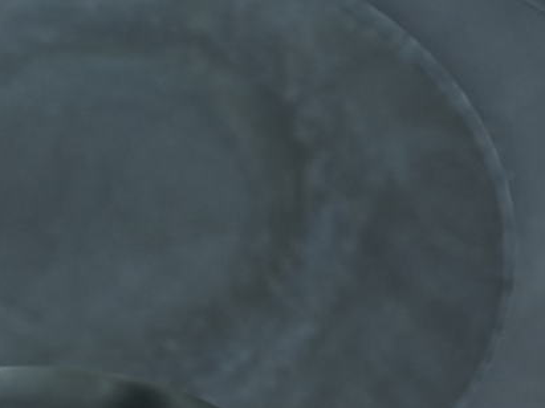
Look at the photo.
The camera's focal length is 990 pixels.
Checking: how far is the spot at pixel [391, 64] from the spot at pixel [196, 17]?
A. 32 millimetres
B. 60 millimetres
A

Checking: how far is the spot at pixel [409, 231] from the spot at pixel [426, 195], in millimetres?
10 millimetres.

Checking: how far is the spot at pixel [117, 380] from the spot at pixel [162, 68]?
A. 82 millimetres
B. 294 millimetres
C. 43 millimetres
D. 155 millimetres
A

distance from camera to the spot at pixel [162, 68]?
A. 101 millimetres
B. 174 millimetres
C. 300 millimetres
B

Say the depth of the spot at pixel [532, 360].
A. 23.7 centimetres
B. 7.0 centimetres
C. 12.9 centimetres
A

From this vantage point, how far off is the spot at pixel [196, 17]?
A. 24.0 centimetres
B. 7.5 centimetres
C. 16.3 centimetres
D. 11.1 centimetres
C

